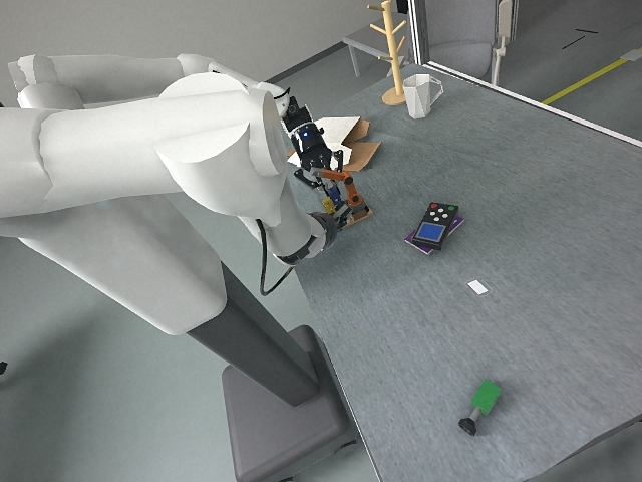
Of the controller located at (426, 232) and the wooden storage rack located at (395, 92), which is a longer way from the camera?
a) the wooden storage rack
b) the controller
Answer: a
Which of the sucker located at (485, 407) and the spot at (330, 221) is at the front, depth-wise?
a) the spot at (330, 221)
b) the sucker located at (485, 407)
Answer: b
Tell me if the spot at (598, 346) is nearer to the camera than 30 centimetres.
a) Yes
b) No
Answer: b
